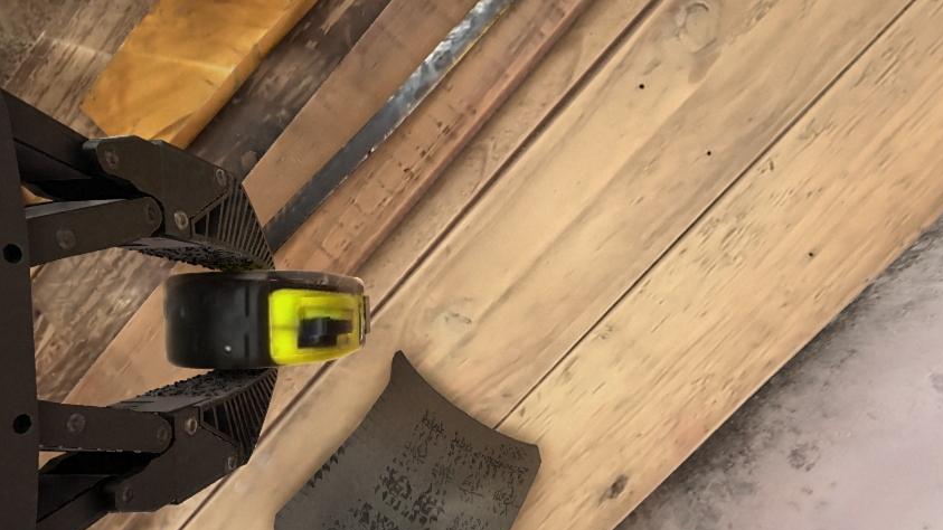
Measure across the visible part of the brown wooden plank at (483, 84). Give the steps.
Actual span ≈ 3.2 cm
Endpoints: (459, 61), (502, 102)
Apparent span = sqrt((502 - 459)^2 + (102 - 61)^2) = 59 px
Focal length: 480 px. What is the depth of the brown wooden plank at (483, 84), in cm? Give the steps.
Depth = focal length * actual span / apparent span = 480 * 3.2 / 59 = 26.0 cm
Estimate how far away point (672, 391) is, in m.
0.273
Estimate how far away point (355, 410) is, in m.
0.293
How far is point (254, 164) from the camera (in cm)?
28.6
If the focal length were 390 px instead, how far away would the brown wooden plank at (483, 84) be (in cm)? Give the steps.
Depth = focal length * actual span / apparent span = 390 * 3.2 / 59 = 21.2 cm
